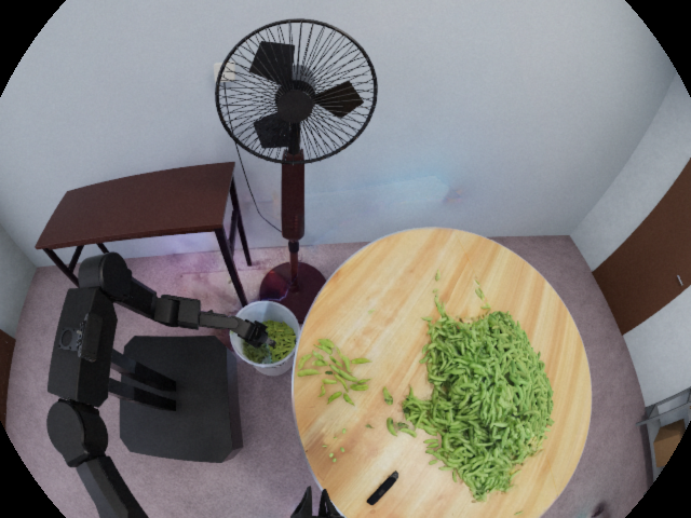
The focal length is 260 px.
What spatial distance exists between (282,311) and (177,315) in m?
0.486

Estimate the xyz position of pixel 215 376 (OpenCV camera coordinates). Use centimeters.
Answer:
(-58.9, 53.0, 100.8)

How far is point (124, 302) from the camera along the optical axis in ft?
1.791

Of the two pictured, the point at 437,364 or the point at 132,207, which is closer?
the point at 437,364

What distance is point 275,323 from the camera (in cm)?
127.2

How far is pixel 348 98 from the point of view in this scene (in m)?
0.628

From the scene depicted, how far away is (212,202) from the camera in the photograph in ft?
3.068

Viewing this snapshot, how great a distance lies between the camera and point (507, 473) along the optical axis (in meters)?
0.472

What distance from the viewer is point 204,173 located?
1040 mm

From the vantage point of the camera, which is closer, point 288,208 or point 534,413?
point 534,413

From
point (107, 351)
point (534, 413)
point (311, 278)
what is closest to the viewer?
point (107, 351)

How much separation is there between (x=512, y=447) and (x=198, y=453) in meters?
1.169

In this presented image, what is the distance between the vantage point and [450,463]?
0.498 metres

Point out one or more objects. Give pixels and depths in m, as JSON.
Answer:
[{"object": "standing fan", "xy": [290, 289], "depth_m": 1.526}, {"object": "white plastic bucket", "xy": [260, 313], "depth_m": 1.210}, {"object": "black utility knife", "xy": [390, 481], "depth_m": 0.467}]

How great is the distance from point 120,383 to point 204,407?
45.9cm

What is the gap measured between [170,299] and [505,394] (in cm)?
112.2

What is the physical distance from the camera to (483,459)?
0.490 meters

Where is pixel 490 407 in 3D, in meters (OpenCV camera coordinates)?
(0.375, 0.384, 0.532)
